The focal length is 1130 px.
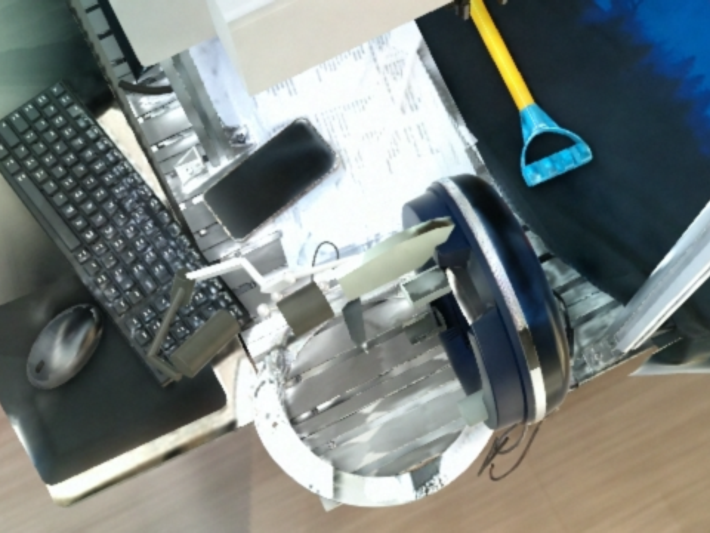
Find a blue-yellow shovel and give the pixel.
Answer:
(519, 92)

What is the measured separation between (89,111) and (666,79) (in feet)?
2.204

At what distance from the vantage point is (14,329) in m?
1.271

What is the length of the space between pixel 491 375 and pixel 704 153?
0.456 m

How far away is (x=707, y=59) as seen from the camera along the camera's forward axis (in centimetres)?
131.3

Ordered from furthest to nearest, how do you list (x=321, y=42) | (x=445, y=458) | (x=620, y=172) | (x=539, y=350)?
1. (x=620, y=172)
2. (x=445, y=458)
3. (x=539, y=350)
4. (x=321, y=42)

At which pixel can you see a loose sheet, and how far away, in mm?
(308, 247), 1264 mm

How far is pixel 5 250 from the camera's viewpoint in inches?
51.15

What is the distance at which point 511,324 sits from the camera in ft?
3.226

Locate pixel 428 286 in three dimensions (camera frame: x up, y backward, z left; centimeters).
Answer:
(-1.9, -105.3, -6.8)

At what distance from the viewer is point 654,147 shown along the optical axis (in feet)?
4.224

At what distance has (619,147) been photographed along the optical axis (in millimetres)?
1289

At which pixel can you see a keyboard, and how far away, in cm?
(138,231), 127.6 cm

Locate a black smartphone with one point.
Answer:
(269,185)

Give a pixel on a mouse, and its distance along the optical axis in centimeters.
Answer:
[77,342], 123.3 centimeters

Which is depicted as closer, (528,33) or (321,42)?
(321,42)

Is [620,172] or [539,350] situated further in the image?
[620,172]

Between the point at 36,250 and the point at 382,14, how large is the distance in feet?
3.813

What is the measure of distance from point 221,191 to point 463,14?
1.126ft

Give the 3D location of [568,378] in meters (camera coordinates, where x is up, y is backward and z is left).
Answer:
(-0.102, -1.034, -0.195)

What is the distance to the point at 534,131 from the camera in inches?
50.38

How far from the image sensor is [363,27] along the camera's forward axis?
0.651ft
